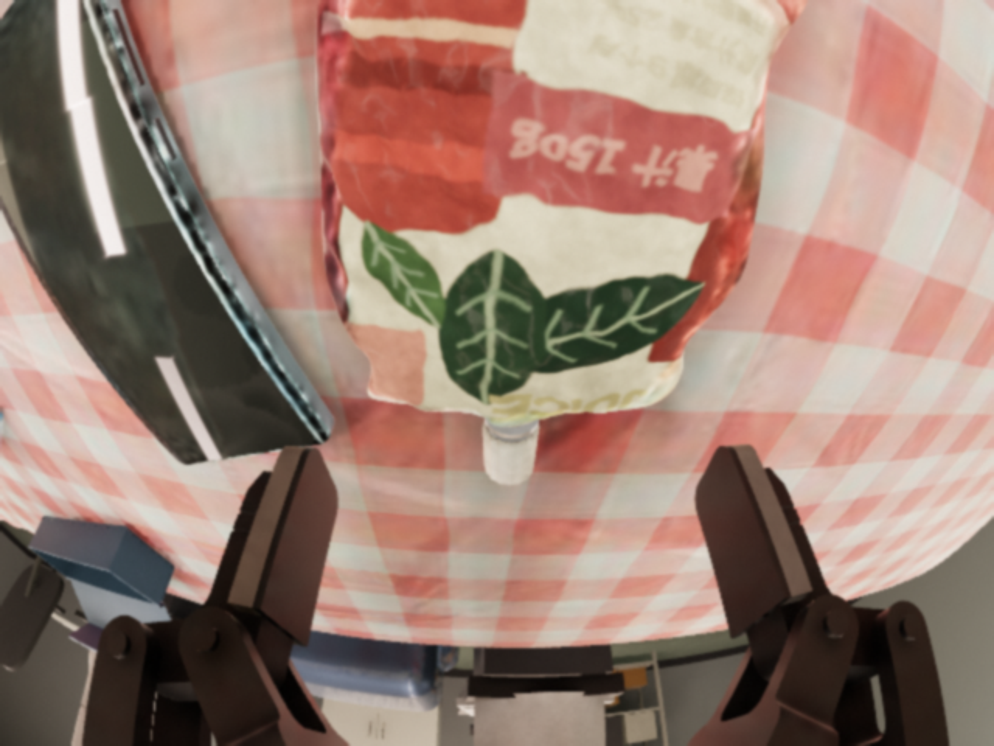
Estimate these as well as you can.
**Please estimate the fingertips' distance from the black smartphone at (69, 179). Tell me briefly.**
roughly 13.4 centimeters

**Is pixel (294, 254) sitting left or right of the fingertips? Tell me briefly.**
Looks like left.

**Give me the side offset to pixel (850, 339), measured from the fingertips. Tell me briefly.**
10.7 centimeters to the right, more or less.

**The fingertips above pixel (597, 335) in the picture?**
No.

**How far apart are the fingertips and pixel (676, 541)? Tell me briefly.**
roughly 13.1 centimeters

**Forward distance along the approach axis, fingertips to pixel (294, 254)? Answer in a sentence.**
I'd say 2.9 centimeters.

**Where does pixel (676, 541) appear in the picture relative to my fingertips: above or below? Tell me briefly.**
In the picture, pixel (676, 541) is below the fingertips.

